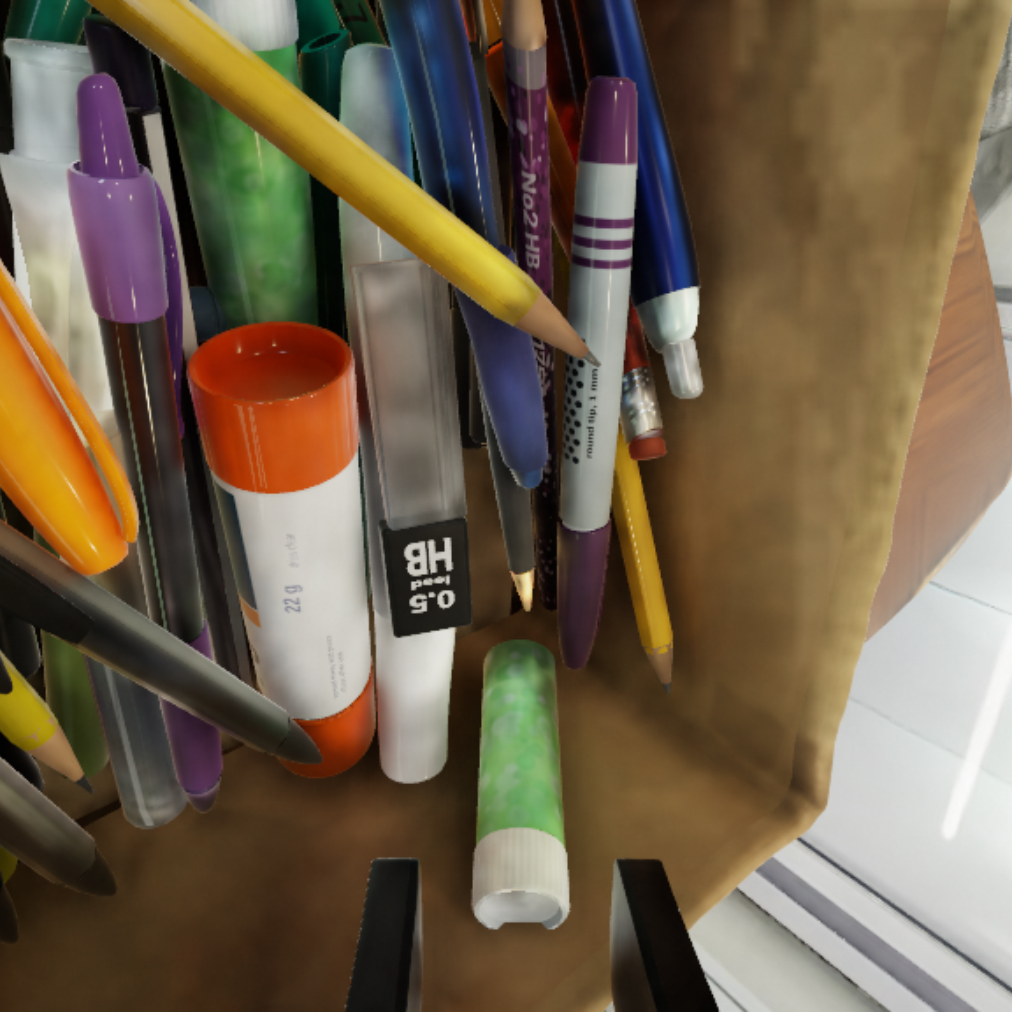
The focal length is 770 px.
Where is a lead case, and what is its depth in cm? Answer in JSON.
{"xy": [419, 320], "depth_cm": 11.9}
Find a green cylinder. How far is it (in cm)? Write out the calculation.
Pixel: (513, 870)
Edge pixels: (520, 678), (520, 922)
Apparent span = 922 - 678 = 244 px
True span: about 5.0 cm
Depth = focal length * true span / apparent span = 770 * 5.0 / 244 = 15.8 cm
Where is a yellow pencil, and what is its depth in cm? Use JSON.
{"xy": [399, 199], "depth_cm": 10.0}
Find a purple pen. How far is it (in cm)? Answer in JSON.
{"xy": [106, 173], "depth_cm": 9.2}
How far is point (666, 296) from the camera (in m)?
0.138
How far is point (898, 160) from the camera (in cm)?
11.7
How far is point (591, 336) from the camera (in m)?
0.140
